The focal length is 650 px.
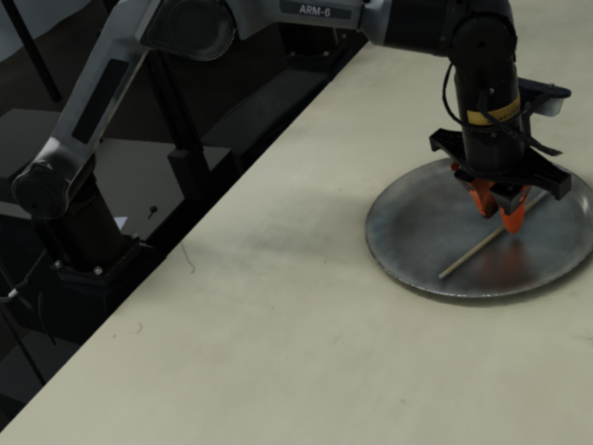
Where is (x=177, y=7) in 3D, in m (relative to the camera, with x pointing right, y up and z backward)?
(-0.103, 0.185, -0.557)

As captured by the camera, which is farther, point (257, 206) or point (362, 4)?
point (257, 206)

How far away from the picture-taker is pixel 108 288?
78.5cm

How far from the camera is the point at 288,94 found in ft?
3.857

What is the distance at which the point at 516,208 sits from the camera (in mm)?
690

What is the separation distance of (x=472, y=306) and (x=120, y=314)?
41.0cm

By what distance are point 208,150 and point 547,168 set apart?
0.732 metres

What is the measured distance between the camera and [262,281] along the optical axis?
0.765 metres

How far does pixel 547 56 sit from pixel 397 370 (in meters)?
0.653

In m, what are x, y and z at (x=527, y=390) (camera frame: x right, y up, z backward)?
(0.203, -0.147, -0.567)

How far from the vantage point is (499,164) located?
25.24 inches

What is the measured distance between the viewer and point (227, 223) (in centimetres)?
87.5

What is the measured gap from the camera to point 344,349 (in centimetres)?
65.3

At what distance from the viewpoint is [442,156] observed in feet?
2.884

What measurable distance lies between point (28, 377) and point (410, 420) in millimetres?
1125

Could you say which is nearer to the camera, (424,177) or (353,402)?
(353,402)

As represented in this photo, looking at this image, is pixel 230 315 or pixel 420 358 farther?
pixel 230 315

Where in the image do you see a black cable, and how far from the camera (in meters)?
(25,352), 0.944 meters
